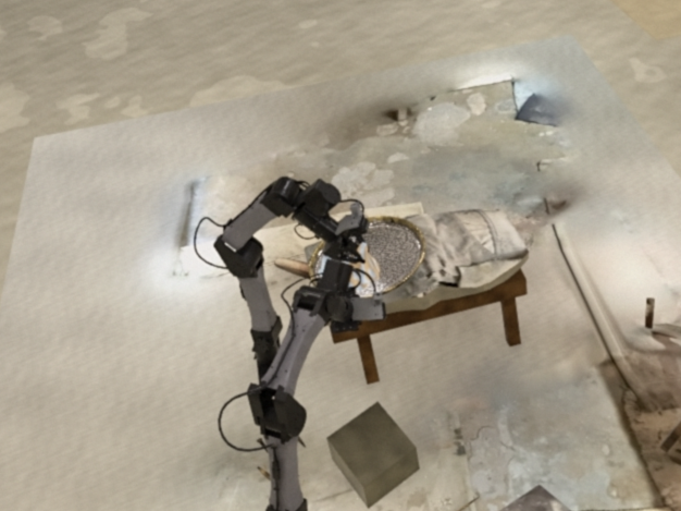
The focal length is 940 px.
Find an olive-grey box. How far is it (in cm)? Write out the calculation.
Location: (363, 446)
Opposite edges: (350, 420), (397, 485)
Size in the image = √((397 − 350)² + (485 − 420)²) = 80 px
True size ≈ 19.7 cm
Depth = focal length × true size ÷ size in the image = 940 × 19.7 ÷ 80 = 231.5 cm
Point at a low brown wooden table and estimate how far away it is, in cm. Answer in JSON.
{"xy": [367, 328], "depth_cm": 238.7}
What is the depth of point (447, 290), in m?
2.367
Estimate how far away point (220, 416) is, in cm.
185.4
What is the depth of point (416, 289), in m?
2.352
